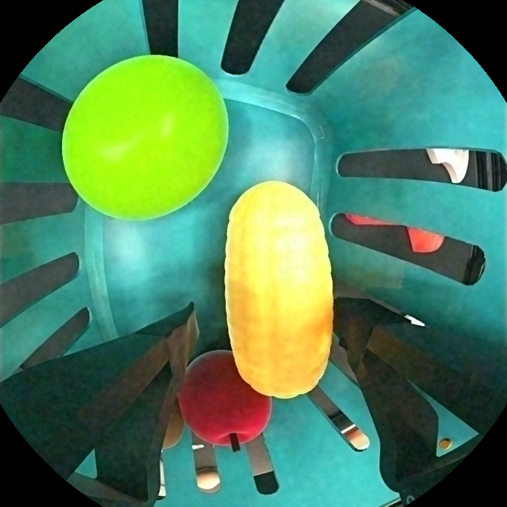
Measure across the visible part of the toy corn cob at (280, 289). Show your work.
Actual size ≈ 3.6 cm
Endpoints: (225, 292), (332, 287)
Apparent size = √((332 - 225)² + (292 - 287)²) = 107 px
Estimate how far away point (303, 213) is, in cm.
5.3
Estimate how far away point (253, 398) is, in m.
0.075
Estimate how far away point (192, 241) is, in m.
0.090
